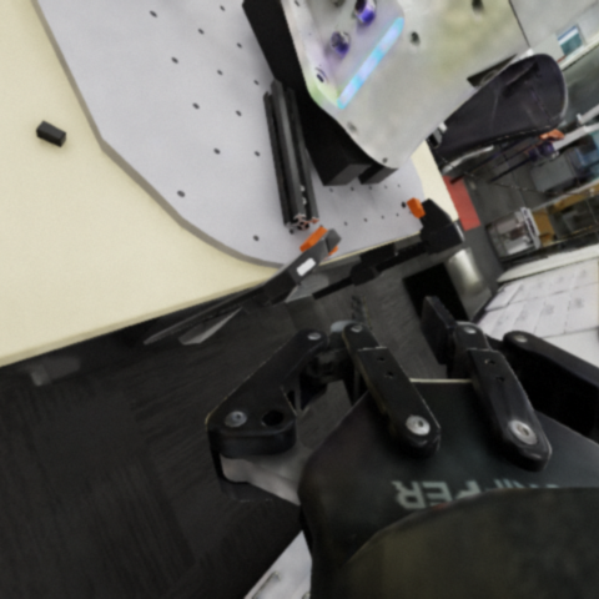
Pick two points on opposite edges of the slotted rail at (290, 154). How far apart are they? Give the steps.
Real span ~ 15.5 cm
Edge pixels: (278, 81), (303, 230)
Span in the image = sqrt((303 - 278)**2 + (230 - 81)**2) = 151 px
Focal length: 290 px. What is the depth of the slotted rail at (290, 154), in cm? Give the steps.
Depth = focal length * real span / span in the image = 290 * 15.5 / 151 = 29.8 cm
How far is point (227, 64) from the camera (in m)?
0.29
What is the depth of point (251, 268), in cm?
25.2
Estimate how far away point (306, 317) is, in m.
1.26
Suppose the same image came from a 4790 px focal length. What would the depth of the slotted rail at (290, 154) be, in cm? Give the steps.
Depth = focal length * real span / span in the image = 4790 * 15.5 / 151 = 491.7 cm
